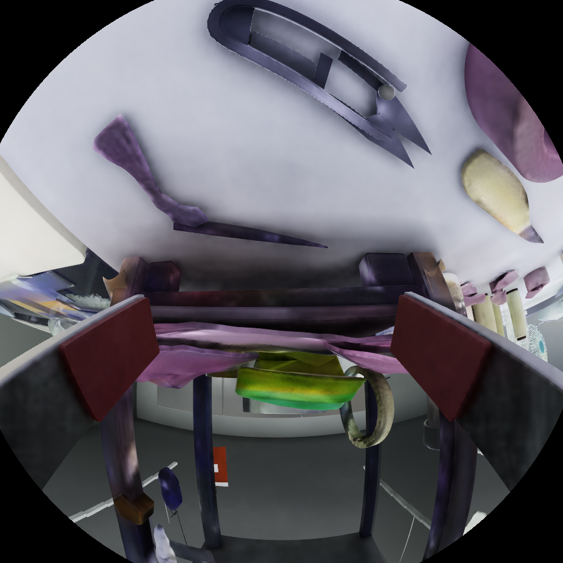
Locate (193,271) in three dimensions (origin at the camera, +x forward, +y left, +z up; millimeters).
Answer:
(206, 90, 11)

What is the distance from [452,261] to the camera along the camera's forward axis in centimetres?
18.9

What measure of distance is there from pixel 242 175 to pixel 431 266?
174 millimetres

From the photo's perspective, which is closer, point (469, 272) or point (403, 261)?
point (403, 261)

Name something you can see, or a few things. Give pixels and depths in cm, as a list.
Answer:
- thread snips (260, 53): 4.1 cm
- dark purple tapered strip (224, 229): 13.3 cm
- pink cloth (256, 330): 11.1 cm

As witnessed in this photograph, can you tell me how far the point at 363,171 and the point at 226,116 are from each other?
0.244 ft

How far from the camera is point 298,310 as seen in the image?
0.139 meters

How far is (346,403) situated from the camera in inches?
11.49

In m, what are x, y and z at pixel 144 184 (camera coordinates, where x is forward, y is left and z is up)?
(0.093, 0.074, 0.054)

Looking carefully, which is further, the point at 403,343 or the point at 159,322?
the point at 159,322

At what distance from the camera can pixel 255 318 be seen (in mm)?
136

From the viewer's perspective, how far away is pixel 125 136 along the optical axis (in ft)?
0.209

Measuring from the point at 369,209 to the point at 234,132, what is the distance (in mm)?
95

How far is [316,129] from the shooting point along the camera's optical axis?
0.258 ft

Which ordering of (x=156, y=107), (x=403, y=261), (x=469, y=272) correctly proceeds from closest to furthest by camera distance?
(x=156, y=107)
(x=403, y=261)
(x=469, y=272)

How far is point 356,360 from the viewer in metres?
0.140

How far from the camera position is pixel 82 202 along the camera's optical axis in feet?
0.318

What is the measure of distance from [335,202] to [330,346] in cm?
9.5
